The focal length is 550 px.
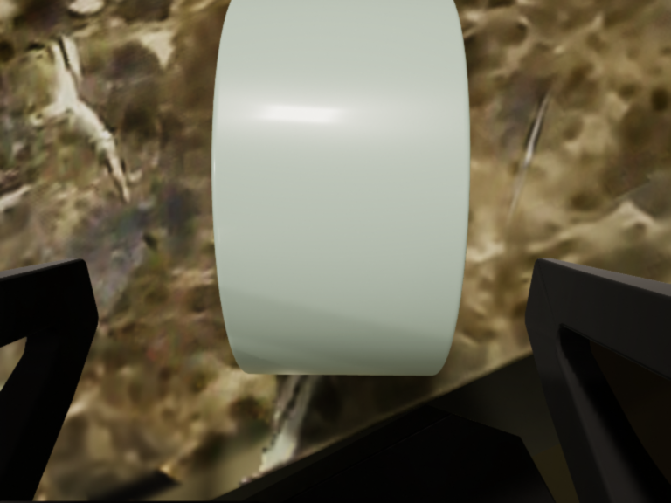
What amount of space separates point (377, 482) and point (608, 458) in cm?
62.8

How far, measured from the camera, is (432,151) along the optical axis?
0.10m

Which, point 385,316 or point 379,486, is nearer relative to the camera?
point 385,316

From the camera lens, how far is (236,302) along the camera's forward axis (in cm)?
11.0

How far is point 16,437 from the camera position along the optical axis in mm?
84

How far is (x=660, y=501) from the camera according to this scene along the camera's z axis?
78 mm

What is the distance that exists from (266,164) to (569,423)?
6.8cm

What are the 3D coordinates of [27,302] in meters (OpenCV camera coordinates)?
(-0.047, 0.008, 0.084)

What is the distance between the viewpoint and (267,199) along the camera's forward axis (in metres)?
0.10

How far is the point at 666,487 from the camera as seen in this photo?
7.9 cm

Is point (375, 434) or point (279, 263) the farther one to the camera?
point (375, 434)

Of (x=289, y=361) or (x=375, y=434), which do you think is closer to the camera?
(x=289, y=361)

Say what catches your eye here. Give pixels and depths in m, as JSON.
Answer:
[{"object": "tape roll", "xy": [362, 129], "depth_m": 0.102}]

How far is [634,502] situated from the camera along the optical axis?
77 mm

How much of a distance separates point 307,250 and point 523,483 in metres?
0.66

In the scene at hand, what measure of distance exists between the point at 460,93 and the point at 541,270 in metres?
0.04

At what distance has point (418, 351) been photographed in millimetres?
120

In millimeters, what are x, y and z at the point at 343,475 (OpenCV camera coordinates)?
(10, 268, 662)
